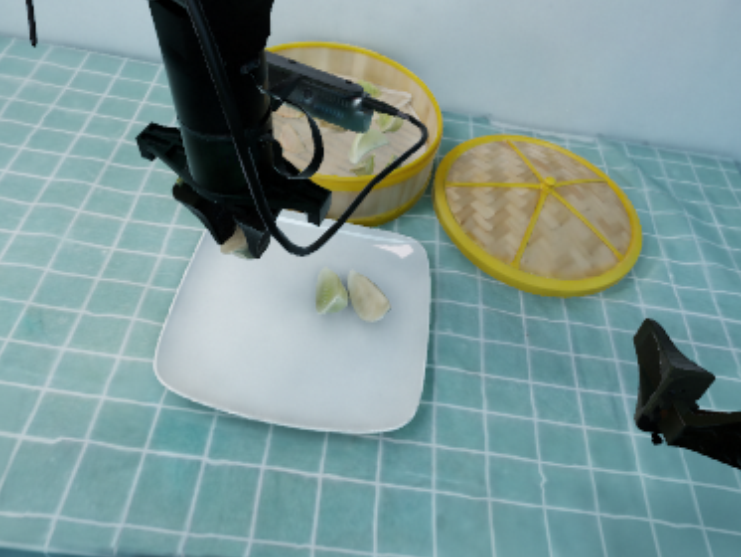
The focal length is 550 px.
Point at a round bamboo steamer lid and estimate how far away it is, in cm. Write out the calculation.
Pixel: (511, 221)
Edge pixels: (437, 167), (633, 265)
Span in the image = √((633 - 437)² + (265 - 167)²) = 219 px
True span ≈ 25.3 cm
Depth = focal length × true span / span in the image = 550 × 25.3 / 219 = 63.5 cm
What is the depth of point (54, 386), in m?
0.458
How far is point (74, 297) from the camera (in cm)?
51.0
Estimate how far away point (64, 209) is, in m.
0.565
